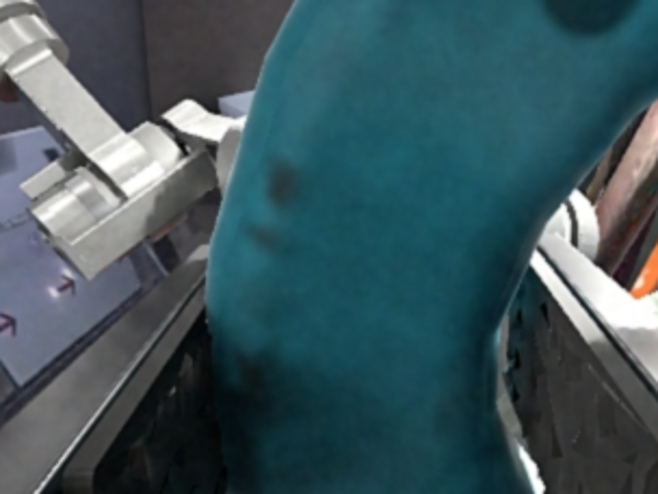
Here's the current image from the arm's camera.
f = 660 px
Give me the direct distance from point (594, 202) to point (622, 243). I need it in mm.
304

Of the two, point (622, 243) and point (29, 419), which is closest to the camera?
point (29, 419)

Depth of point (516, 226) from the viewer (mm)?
62

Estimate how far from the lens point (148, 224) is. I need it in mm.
480

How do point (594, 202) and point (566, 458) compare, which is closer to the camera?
point (566, 458)

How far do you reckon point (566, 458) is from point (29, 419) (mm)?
46

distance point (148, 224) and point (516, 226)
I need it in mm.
442

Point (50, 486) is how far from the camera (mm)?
40

